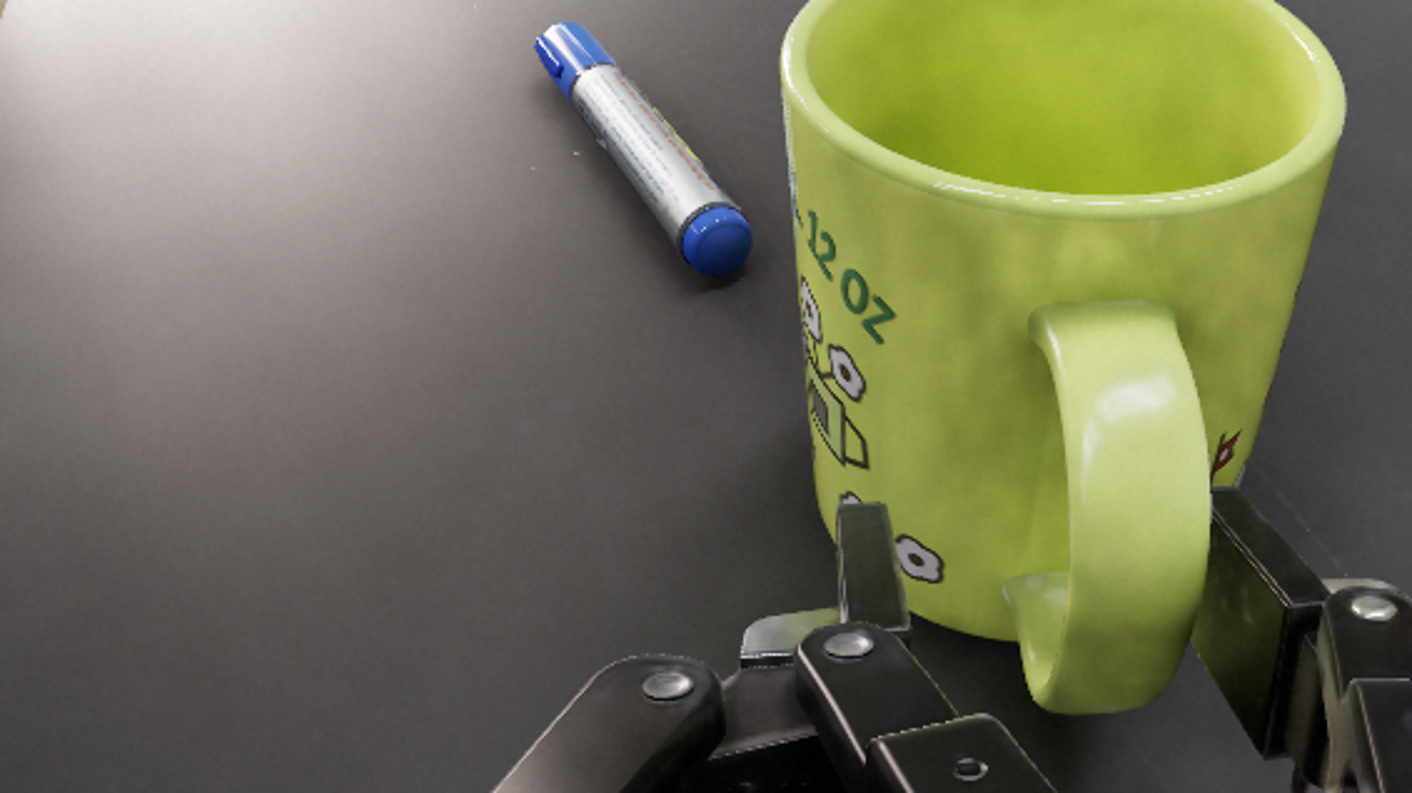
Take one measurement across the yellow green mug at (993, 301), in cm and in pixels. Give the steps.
Actual size ≈ 7.7 cm
Opposite edges: (796, 248), (1274, 378)
Size in the image = √((1274 − 796)² + (378 − 248)²) = 495 px
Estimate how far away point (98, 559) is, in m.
0.241
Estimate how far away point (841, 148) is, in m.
0.161
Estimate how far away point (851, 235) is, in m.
0.170
